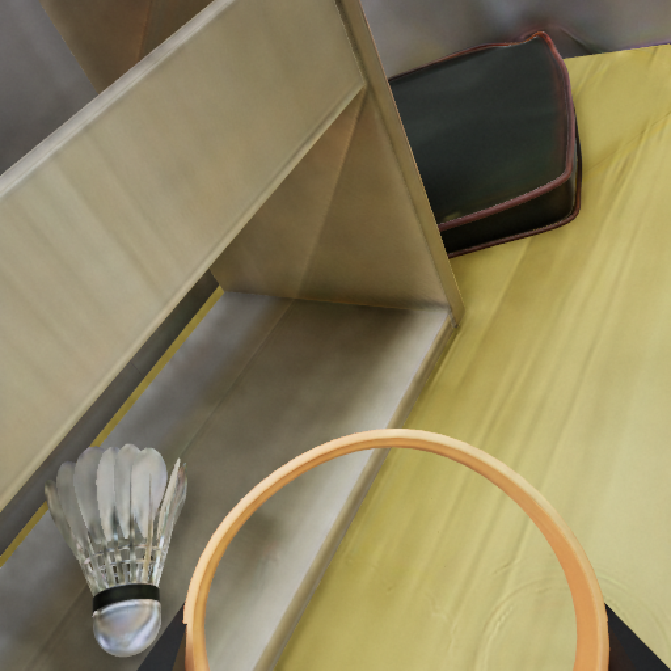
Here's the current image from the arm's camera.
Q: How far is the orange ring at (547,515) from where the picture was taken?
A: Around 4.6 inches.
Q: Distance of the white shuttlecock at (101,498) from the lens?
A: Around 11.3 inches.
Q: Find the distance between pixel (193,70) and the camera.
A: Around 8.3 inches.
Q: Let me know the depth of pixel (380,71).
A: Around 11.4 inches.
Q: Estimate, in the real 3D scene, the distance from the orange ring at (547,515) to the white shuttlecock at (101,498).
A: Around 8.6 inches.
